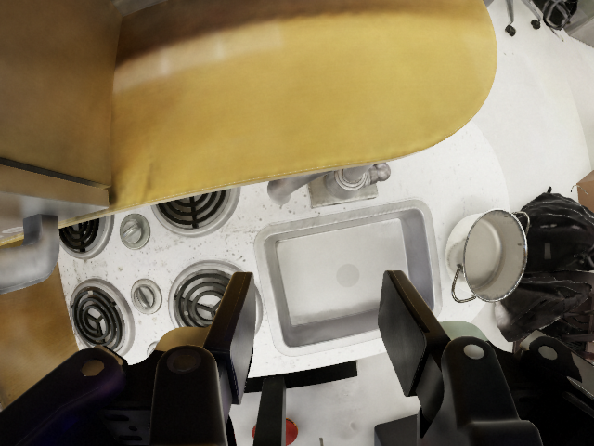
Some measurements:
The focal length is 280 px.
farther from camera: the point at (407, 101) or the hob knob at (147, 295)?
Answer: the hob knob at (147, 295)
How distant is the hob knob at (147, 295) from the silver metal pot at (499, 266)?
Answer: 21.2 inches
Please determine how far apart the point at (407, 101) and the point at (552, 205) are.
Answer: 46.7 inches
